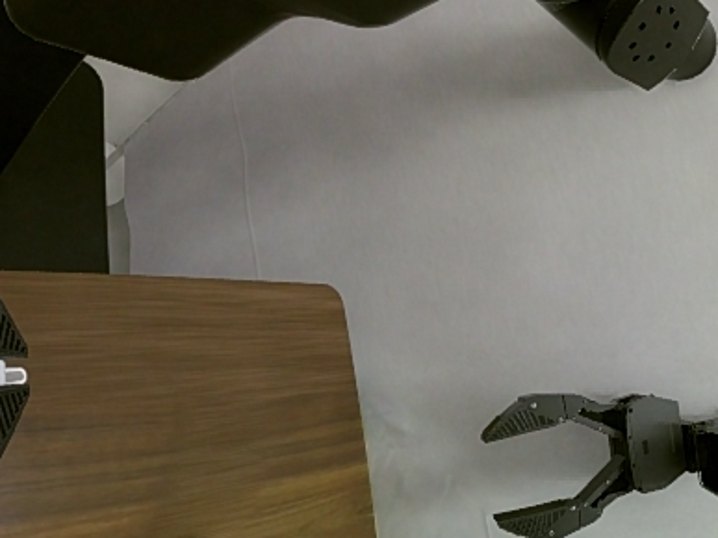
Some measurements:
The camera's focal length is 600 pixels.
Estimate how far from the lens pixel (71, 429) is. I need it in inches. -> The depth is 17.8 in.
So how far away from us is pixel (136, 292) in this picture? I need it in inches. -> About 21.4 in.
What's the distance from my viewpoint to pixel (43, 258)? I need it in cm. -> Maybe 88.2 cm.
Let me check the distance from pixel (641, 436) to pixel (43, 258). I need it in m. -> It comes to 0.879 m.
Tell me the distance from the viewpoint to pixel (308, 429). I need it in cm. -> It's about 66.1 cm away.
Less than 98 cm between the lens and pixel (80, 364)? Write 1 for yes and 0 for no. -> 1
